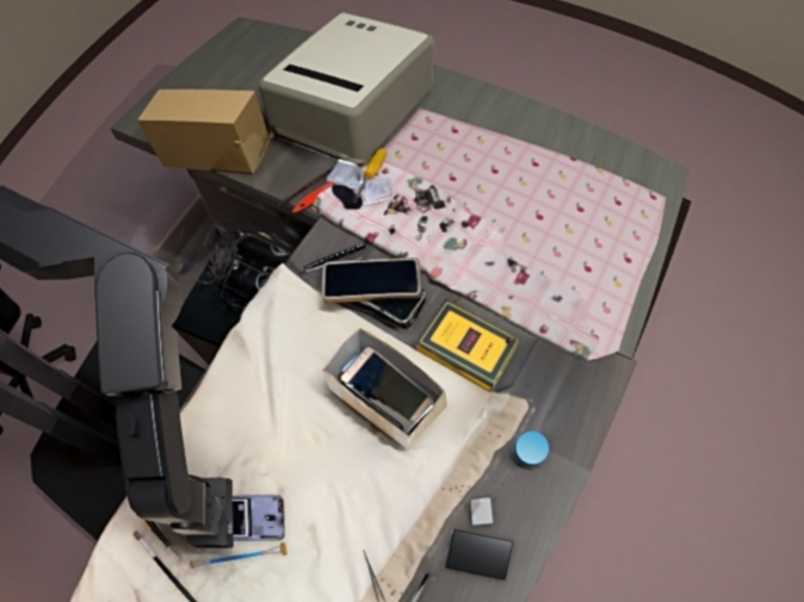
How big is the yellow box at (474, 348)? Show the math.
Physical span: about 15.4 cm
Opposite edges: (429, 323), (505, 366)
Apparent span = sqrt((505 - 429)^2 + (366 - 323)^2) = 87 px
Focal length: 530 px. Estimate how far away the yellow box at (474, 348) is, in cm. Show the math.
Distance = focal length * physical span / apparent span = 530 * 15.4 / 87 = 93.8 cm
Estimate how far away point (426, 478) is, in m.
0.876
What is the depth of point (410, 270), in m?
0.951
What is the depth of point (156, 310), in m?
0.548
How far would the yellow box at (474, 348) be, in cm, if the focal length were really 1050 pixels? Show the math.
Distance = focal length * physical span / apparent span = 1050 * 15.4 / 87 = 185.9 cm
